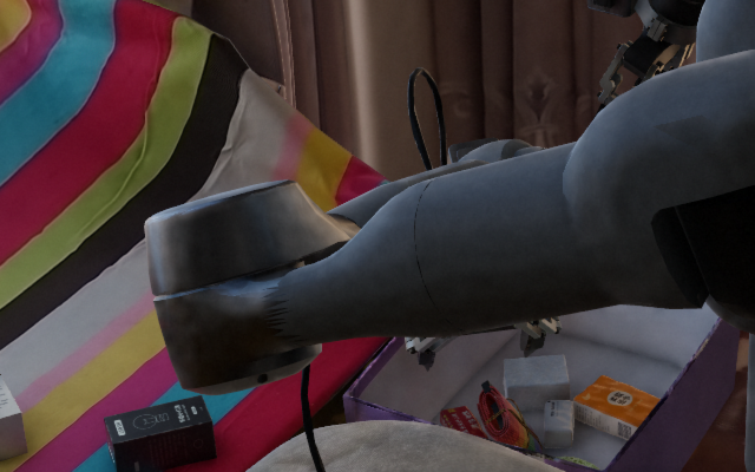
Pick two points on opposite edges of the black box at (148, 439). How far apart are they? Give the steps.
True size ≈ 8.7 cm
Endpoints: (108, 449), (213, 425)
Size in the image = √((213 − 108)² + (449 − 425)²) = 108 px
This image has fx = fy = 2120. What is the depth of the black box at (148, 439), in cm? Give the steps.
Distance = focal length × true size ÷ size in the image = 2120 × 8.7 ÷ 108 = 170.8 cm
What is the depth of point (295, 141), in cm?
205.7
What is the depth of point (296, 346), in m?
1.198
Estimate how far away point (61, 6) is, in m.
2.133
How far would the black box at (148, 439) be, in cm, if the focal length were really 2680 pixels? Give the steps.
Distance = focal length × true size ÷ size in the image = 2680 × 8.7 ÷ 108 = 215.9 cm
